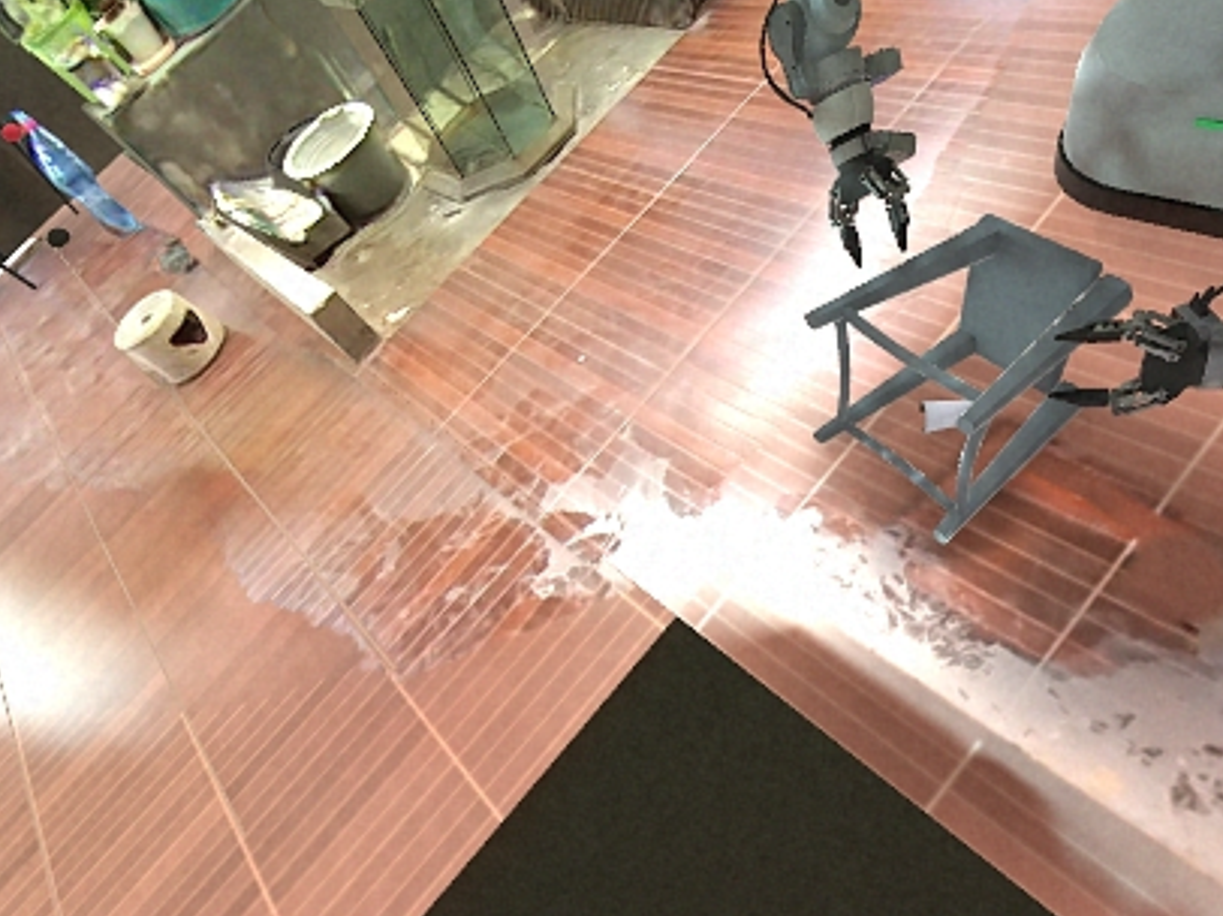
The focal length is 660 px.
Checking the blue-grey stool at pixel <1022, 314> against the dark bucket, the farther from the camera turns out to be the dark bucket.
Edge to edge, the dark bucket spans about 38 centimeters.
